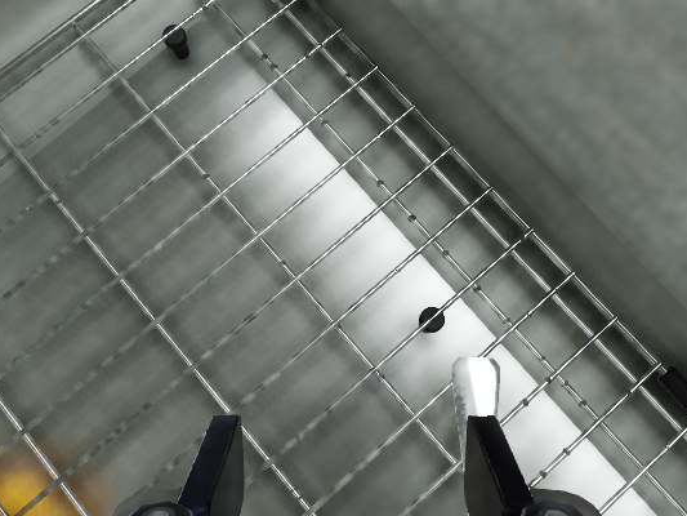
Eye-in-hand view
I'd like the distance from the camera to the point at (659, 288).
(A) 50.7 centimetres
(B) 30.0 centimetres
(C) 17.8 centimetres
B
In this image, which is closer: the point at (437, 225) or the point at (580, 139)?
(A) the point at (580, 139)
(B) the point at (437, 225)
A
If I'm looking through this camera, how far away is the sink rack at (676, 388)?
(A) 8.4 centimetres
(B) 57.6 centimetres
(C) 15.9 centimetres
(D) 30.3 centimetres
D
Given 60 centimetres, is the point at (569, 79) nearer the camera than that?
(A) No
(B) Yes
B
The point at (156, 207) is less than 20 centimetres from camera, true?
(A) No
(B) Yes
A
From the camera's point of view, is the point at (477, 185) more than 20 centimetres away?
(A) Yes
(B) No
A
The point at (23, 118) — depth?
(A) 35.4 centimetres
(B) 75.5 centimetres
(C) 16.6 centimetres
A
How far would I have to move to get from the sink rack at (676, 388) to the point at (580, 139) in a straight line?
(A) 12.0 centimetres
(B) 25.2 centimetres
A
